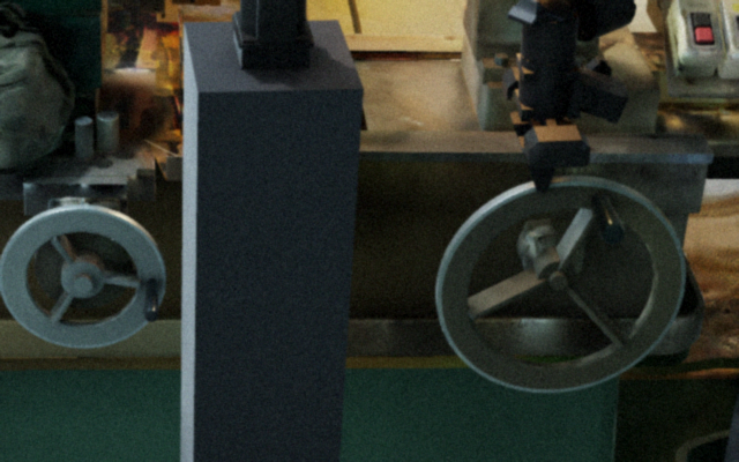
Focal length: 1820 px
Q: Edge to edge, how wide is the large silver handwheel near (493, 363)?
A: The span of the large silver handwheel near (493, 363) from edge to edge is 0.28 meters.
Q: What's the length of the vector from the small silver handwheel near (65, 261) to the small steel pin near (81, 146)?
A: distance from the small silver handwheel near (65, 261) to the small steel pin near (81, 146) is roughly 0.14 meters
